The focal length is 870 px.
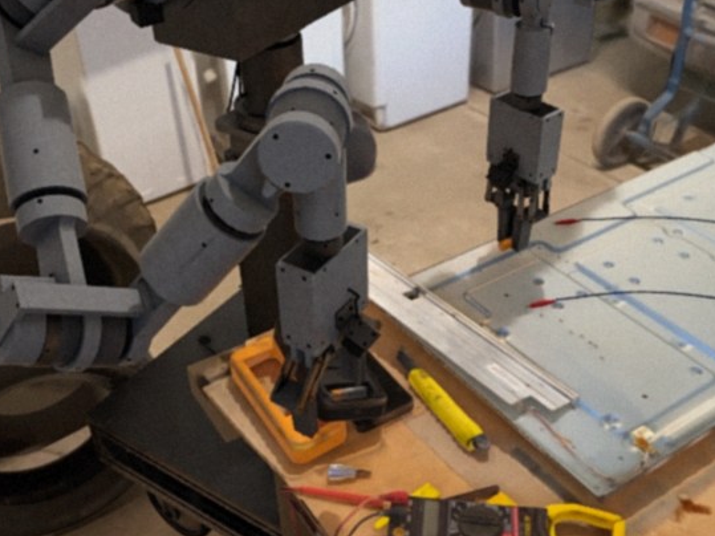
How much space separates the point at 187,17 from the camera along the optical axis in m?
1.19

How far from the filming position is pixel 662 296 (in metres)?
1.20

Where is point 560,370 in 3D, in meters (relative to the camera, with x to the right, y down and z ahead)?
(0.250, 0.127, 1.088)

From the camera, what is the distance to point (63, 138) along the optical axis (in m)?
0.83

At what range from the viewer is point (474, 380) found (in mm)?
1080

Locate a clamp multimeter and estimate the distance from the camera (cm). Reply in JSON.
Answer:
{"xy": [442, 527], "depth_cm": 89.8}

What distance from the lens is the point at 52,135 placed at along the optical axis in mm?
819

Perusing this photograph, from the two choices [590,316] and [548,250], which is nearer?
[590,316]

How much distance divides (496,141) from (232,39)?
0.38m

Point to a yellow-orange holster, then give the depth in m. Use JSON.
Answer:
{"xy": [271, 411], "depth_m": 1.046}

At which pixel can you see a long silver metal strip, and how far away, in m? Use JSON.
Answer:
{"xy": [520, 378], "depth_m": 1.062}

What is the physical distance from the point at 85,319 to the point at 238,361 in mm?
387

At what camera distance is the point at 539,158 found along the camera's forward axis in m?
1.13

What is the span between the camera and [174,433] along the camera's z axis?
1707 millimetres

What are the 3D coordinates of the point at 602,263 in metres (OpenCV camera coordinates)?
(0.351, -0.006, 1.267)

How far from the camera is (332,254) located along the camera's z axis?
2.520 ft

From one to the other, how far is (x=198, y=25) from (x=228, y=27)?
5.7cm

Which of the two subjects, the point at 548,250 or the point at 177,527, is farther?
the point at 177,527

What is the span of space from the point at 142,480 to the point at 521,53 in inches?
46.09

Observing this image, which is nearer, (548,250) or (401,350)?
(401,350)
